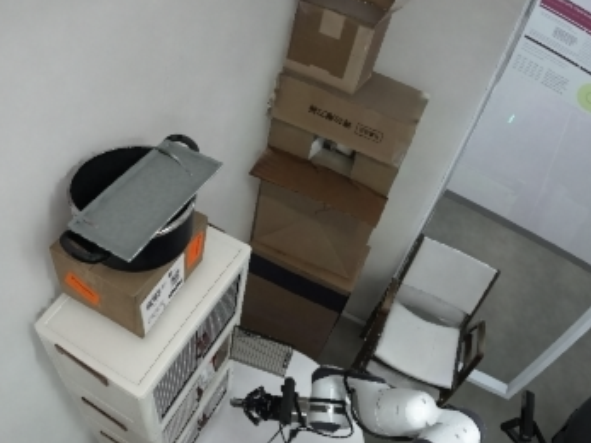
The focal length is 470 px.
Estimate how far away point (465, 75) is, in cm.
165.4
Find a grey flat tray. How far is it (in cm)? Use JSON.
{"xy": [135, 215], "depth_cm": 78.1}
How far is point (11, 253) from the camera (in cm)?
77.4
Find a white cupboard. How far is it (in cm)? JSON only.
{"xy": [157, 431], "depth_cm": 106.1}
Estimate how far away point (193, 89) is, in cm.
115.0
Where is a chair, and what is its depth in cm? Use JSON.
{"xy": [452, 273], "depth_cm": 232.6}
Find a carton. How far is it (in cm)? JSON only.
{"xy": [322, 26], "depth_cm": 142.7}
